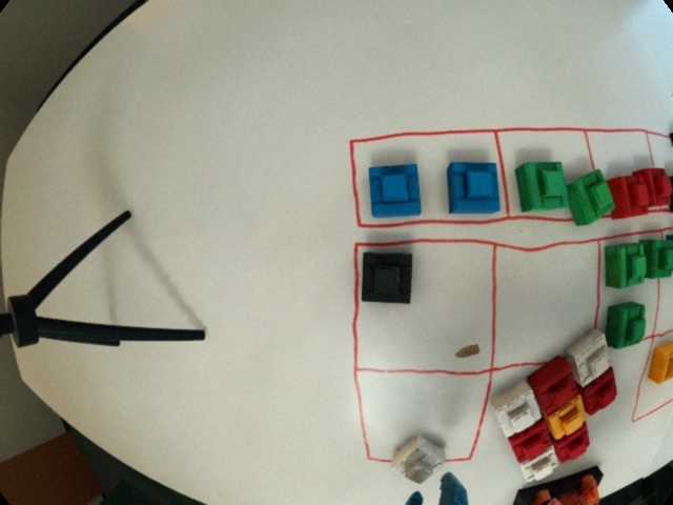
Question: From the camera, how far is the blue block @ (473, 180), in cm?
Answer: about 15.4 centimetres

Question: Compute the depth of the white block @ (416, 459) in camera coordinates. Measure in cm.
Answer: about 17.4 centimetres

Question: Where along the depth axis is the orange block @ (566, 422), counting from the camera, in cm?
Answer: about 13.8 centimetres

